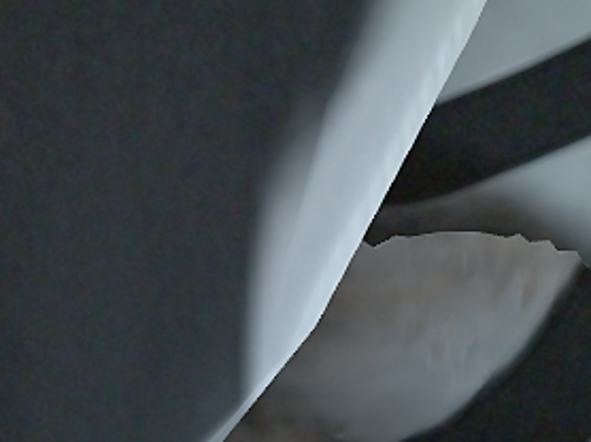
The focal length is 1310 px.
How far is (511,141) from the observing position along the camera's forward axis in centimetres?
7.8

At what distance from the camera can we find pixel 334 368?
0.249 ft

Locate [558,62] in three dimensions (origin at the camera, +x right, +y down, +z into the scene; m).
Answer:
(0.015, -0.009, 0.076)

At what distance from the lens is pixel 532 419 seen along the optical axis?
0.07m

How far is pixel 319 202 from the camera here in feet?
0.12

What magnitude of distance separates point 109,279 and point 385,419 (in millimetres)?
48

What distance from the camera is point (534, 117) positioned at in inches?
3.05

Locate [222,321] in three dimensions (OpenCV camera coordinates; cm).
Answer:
(-0.2, 0.3, 3.8)

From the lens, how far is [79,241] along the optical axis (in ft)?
0.10

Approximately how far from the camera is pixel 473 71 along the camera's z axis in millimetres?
76

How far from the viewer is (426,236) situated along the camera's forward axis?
7.6cm

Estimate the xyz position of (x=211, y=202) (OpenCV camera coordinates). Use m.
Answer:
(-0.002, 0.000, 0.034)

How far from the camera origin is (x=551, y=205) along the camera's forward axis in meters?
0.08
